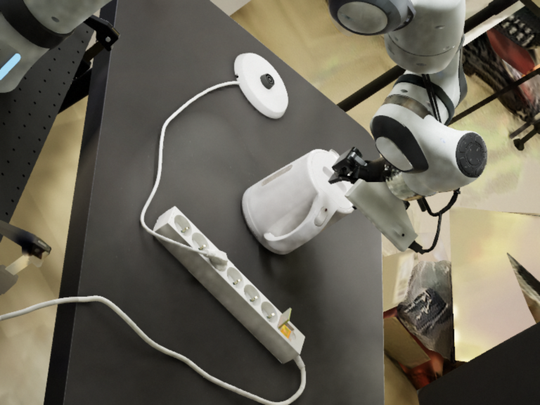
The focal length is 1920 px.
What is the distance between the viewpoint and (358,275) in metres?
3.498

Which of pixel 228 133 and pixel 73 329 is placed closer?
pixel 73 329

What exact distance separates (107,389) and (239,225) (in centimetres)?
56.7

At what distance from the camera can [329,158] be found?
3283mm

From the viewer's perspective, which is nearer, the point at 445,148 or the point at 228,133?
the point at 445,148

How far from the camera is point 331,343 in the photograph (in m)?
3.317

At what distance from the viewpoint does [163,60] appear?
131.98 inches

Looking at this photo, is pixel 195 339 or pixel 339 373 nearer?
pixel 195 339

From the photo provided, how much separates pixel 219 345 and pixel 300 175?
348mm

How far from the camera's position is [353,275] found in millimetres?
3486

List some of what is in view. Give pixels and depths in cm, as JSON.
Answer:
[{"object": "power strip cable", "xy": [178, 356], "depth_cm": 295.0}, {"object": "power cord", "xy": [193, 249], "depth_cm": 303.4}, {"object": "white power strip", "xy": [242, 294], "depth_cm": 310.9}]

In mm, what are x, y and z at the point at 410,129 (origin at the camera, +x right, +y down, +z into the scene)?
(212, -110, 2891)

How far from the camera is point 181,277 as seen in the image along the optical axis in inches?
121.06

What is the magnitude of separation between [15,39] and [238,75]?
84.2cm

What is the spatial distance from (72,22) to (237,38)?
89.5cm

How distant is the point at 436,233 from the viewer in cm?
306.8

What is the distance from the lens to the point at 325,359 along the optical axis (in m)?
3.277

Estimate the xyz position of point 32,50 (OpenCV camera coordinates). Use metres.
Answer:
(-0.339, -0.218, 2.746)
